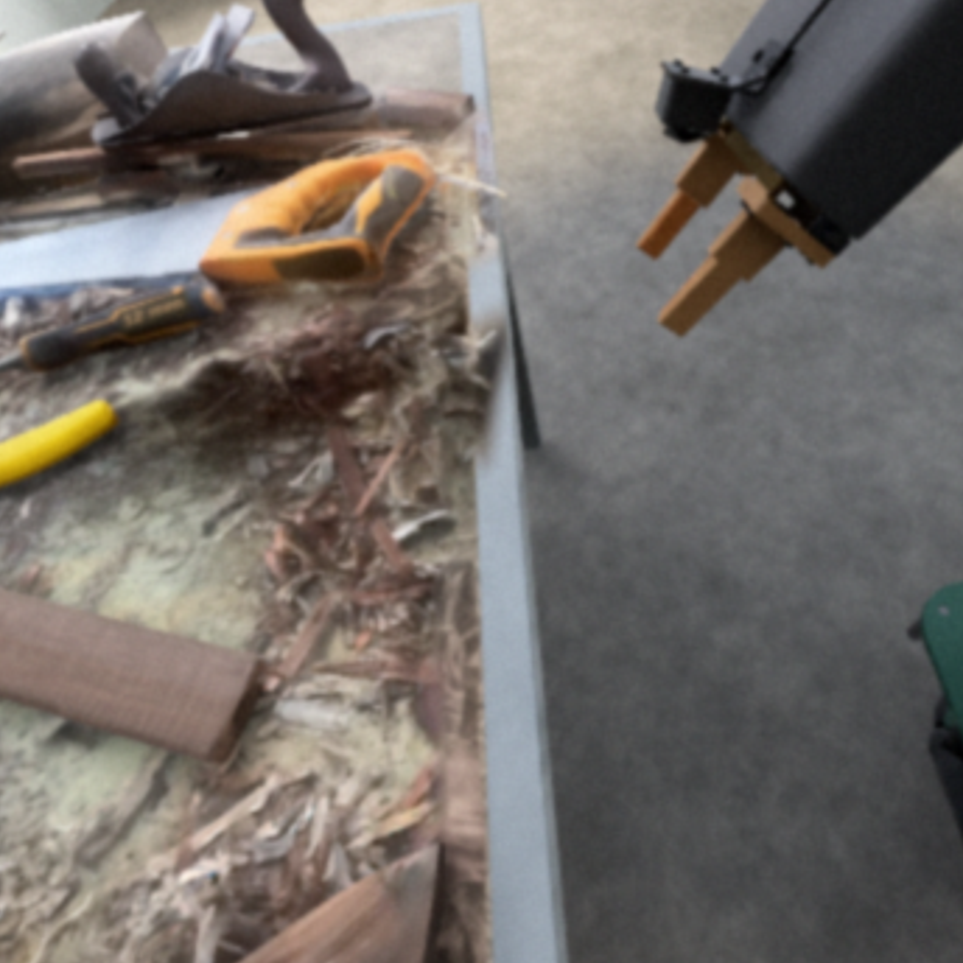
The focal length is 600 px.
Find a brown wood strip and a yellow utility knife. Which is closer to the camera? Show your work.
Brown wood strip: at (74, 664), depth ≈ 29.7 cm
Yellow utility knife: at (90, 424), depth ≈ 39.1 cm
Comparison: 29.7 < 39.1
Answer: brown wood strip
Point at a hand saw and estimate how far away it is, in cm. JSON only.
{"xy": [230, 222], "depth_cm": 47.1}
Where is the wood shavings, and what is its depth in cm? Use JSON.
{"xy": [334, 841], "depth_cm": 25.1}
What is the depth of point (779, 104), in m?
0.220
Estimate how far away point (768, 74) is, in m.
0.225
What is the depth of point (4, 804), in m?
0.280
